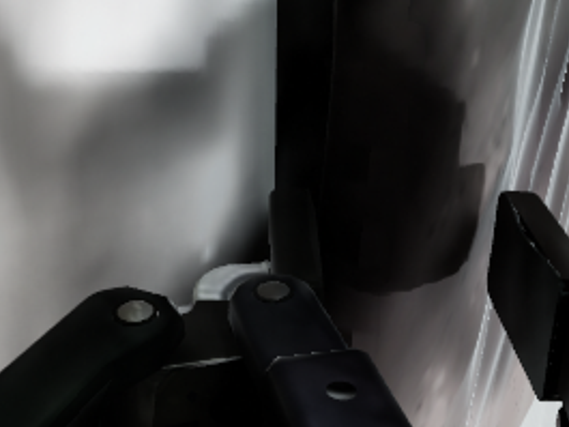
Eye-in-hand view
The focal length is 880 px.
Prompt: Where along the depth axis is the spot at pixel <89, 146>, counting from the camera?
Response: About 4.9 in.

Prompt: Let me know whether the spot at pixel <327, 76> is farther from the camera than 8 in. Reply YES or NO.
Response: NO.

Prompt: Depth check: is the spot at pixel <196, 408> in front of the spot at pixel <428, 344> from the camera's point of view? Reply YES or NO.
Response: YES.

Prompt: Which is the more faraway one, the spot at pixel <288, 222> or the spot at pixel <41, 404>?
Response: The spot at pixel <288, 222>.

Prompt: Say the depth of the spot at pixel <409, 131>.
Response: About 5.7 in.

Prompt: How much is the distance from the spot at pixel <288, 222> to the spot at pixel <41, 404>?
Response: About 2.4 in.

